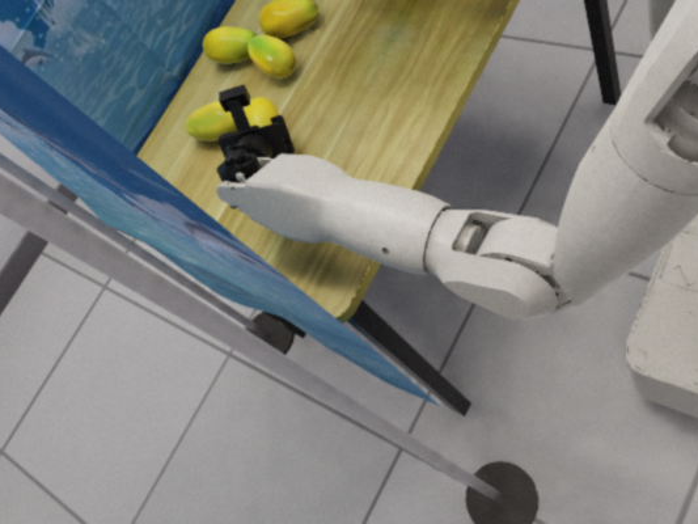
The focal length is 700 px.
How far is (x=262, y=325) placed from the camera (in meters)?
2.001

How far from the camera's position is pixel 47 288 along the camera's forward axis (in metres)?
2.463

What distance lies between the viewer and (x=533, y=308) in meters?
0.816

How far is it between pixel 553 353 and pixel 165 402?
1.103 metres

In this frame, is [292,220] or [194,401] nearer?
[292,220]

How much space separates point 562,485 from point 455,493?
0.239 metres

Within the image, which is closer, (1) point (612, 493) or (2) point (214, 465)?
(1) point (612, 493)

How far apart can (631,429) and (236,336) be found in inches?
45.19

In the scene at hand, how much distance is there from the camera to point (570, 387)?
1591mm

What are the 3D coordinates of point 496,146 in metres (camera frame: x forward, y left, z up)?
(1.945, -0.410, 0.321)

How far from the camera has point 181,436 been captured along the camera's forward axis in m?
1.971

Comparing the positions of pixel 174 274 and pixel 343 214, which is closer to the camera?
pixel 343 214

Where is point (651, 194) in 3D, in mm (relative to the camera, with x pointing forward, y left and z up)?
(585, -253, 56)

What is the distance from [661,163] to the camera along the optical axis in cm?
55.3

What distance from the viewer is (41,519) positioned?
2052mm

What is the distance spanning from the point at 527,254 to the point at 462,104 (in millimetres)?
420

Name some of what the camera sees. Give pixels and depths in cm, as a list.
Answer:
- green tinged papaya (275, 60): 125.5 cm
- yellow papaya (233, 45): 132.9 cm

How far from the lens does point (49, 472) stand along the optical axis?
6.936 feet
